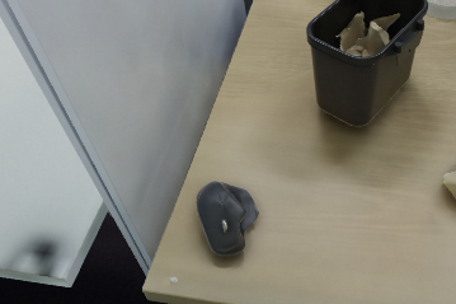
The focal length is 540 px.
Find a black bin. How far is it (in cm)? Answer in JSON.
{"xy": [361, 93], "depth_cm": 80.3}
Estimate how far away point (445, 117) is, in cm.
88.4
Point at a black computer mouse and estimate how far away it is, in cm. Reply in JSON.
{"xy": [225, 229], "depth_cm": 71.6}
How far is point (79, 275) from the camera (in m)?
1.633
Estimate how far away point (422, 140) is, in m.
0.854
